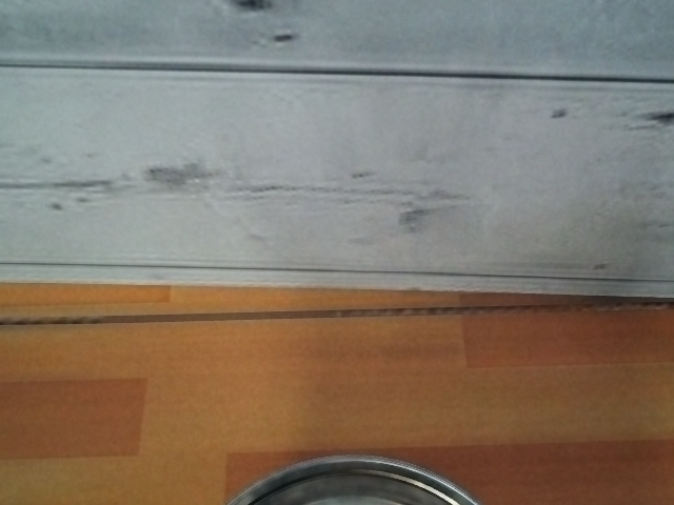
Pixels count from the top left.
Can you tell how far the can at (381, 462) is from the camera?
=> 12.6 cm
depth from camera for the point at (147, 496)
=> 24.7 cm
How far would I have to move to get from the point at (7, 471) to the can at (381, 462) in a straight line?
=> 17.9 cm
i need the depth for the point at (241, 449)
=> 25.3 cm
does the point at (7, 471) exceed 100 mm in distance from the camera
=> Yes
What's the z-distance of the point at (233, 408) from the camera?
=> 26.1 cm
